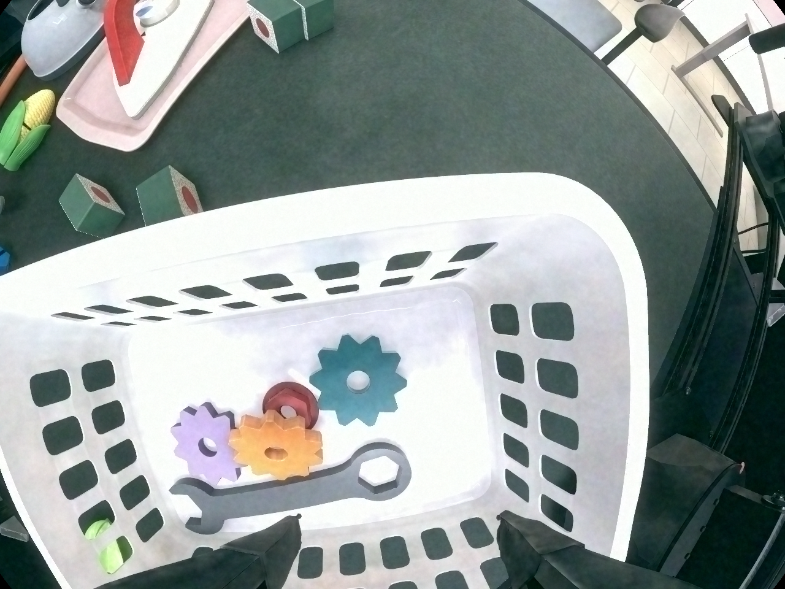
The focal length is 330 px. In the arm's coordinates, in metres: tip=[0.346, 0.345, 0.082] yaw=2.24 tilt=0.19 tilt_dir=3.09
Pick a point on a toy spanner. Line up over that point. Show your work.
Toy spanner: at (283, 498)
Where the gripper would land: (374, 427)
Gap right in the picture ≈ -0.057 m
Gap up in the picture ≈ -0.045 m
Picture right, in the arm's axes = (cos(yaw), sin(yaw)) = (cos(2.24), sin(2.24)) = (-0.620, 0.784)
Picture up, in the arm's axes = (-sin(yaw), cos(yaw)) = (-0.784, -0.620)
Move = gap right × picture right + gap up × picture up = -0.057 × (-0.620, 0.784) + (-0.045) × (-0.784, -0.620) = (0.071, -0.017) m
Goal = tip + move = (0.346, 0.345) + (0.071, -0.017) = (0.417, 0.328) m
Length of the move = √(0.071² + (-0.017)²) = 0.073 m
Lined up to begin with (within 0.02 m)? 0.073 ≥ 0.02, so no
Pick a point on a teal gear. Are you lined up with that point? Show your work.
Teal gear: at (382, 399)
Where the gripper would land: (374, 427)
Gap right in the picture ≈ 0.005 m
Gap up in the picture ≈ 0.020 m
Picture right, in the arm's axes = (cos(yaw), sin(yaw)) = (cos(2.24), sin(2.24)) = (-0.620, 0.784)
Picture up, in the arm's axes = (-sin(yaw), cos(yaw)) = (-0.784, -0.620)
Move = gap right × picture right + gap up × picture up = 0.005 × (-0.620, 0.784) + 0.020 × (-0.784, -0.620) = (-0.019, -0.008) m
Goal = tip + move = (0.346, 0.345) + (-0.019, -0.008) = (0.327, 0.337) m
Length of the move = √((-0.019)² + (-0.008)²) = 0.021 m
Lined up (within 0.02 m)? 0.021 ≥ 0.02, so no
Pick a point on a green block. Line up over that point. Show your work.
Green block: at (81, 208)
Where the gripper would land: (374, 427)
Gap right in the picture ≈ -0.184 m
Gap up in the picture ≈ 0.129 m
Picture right, in the arm's axes = (cos(yaw), sin(yaw)) = (cos(2.24), sin(2.24)) = (-0.620, 0.784)
Picture up, in the arm's axes = (-sin(yaw), cos(yaw)) = (-0.784, -0.620)
Move = gap right × picture right + gap up × picture up = -0.184 × (-0.620, 0.784) + 0.129 × (-0.784, -0.620) = (0.013, -0.224) m
Goal = tip + move = (0.346, 0.345) + (0.013, -0.224) = (0.359, 0.121) m
Length of the move = √(0.013² + (-0.224)²) = 0.224 m
Lined up to begin with (within 0.02 m)? 0.224 ≥ 0.02, so no
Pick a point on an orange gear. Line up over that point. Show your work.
Orange gear: at (297, 451)
Where the gripper would land: (374, 427)
Gap right in the picture ≈ -0.043 m
Gap up in the picture ≈ -0.006 m
Picture right, in the arm's axes = (cos(yaw), sin(yaw)) = (cos(2.24), sin(2.24)) = (-0.620, 0.784)
Picture up, in the arm's axes = (-sin(yaw), cos(yaw)) = (-0.784, -0.620)
Move = gap right × picture right + gap up × picture up = -0.043 × (-0.620, 0.784) + (-0.006) × (-0.784, -0.620) = (0.031, -0.030) m
Goal = tip + move = (0.346, 0.345) + (0.031, -0.030) = (0.377, 0.315) m
Length of the move = √(0.031² + (-0.030)²) = 0.043 m
Lined up to begin with (within 0.02 m)? 0.043 ≥ 0.02, so no
